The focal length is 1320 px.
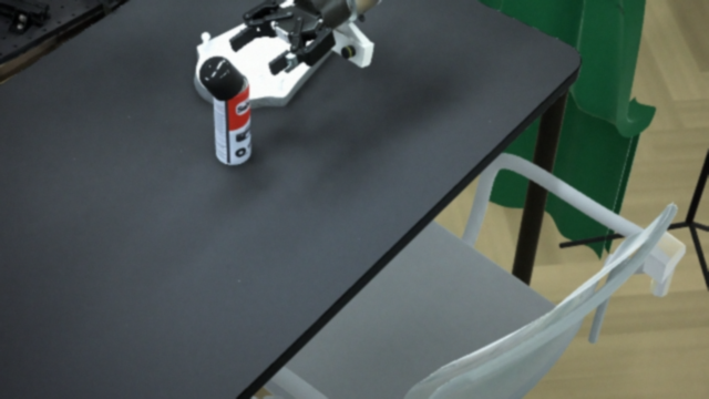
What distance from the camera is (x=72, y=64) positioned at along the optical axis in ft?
7.02

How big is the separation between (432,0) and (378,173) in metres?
0.45

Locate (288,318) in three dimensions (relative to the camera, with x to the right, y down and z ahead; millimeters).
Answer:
(-89, 161, 1786)

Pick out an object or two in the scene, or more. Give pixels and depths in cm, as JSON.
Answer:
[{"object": "black can lid", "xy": [232, 82], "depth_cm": 187.4}]

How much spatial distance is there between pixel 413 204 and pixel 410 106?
0.22 meters

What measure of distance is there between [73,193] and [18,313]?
0.760ft

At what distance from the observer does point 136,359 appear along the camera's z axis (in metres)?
1.73

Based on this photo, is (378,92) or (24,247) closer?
(24,247)

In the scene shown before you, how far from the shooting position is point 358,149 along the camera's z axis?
202.6 centimetres

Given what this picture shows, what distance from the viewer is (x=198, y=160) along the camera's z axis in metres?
2.00

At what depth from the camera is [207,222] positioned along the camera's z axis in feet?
6.25

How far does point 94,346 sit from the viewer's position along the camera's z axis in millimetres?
1740

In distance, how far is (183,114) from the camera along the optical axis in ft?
6.78

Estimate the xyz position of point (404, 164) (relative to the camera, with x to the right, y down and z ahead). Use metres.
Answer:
(0.076, -0.053, 2.006)

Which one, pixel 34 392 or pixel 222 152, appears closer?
pixel 34 392

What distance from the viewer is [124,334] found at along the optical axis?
69.13 inches

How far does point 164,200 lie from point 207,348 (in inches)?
11.20
